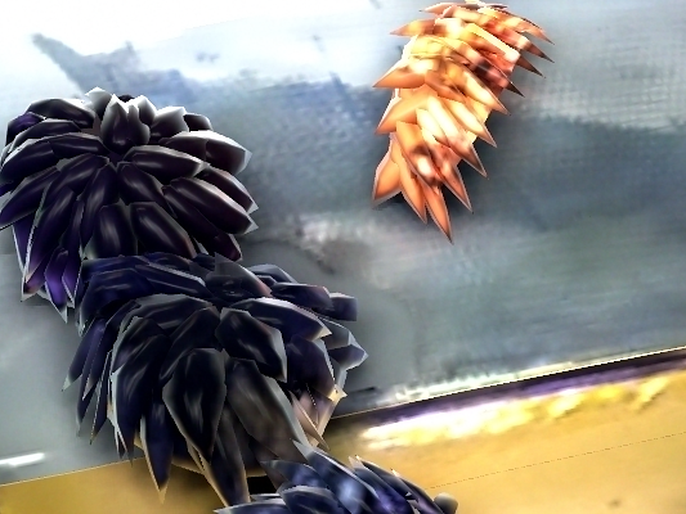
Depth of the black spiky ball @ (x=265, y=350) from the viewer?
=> It's roughly 0.710m from the lens.
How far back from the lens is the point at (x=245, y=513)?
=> It's roughly 0.663m from the lens.
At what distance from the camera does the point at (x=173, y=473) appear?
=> The camera is 0.730m from the point at (x=173, y=473).
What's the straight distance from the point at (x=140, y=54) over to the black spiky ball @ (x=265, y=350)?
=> They're about 0.123m apart.
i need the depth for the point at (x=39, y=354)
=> The camera is 0.748m from the point at (x=39, y=354).
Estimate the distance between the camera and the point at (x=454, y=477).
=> Somewhere near 0.733m.
